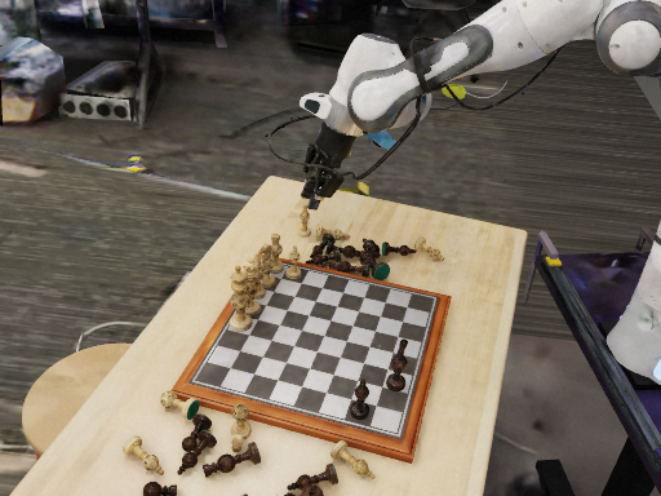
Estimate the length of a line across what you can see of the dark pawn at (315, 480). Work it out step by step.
Physical size ≈ 5.8 cm
Edge pixels: (297, 489), (336, 471)
Size in the image = √((336 − 297)² + (489 − 471)²) = 43 px
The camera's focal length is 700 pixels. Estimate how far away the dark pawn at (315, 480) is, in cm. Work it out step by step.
Distance = focal length × physical size ÷ size in the image = 700 × 5.8 ÷ 43 = 94.4 cm
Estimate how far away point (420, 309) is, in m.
1.250
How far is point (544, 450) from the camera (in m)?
2.228
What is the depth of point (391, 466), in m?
1.000
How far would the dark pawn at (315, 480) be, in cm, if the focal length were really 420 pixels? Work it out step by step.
Distance = focal length × physical size ÷ size in the image = 420 × 5.8 ÷ 43 = 56.7 cm
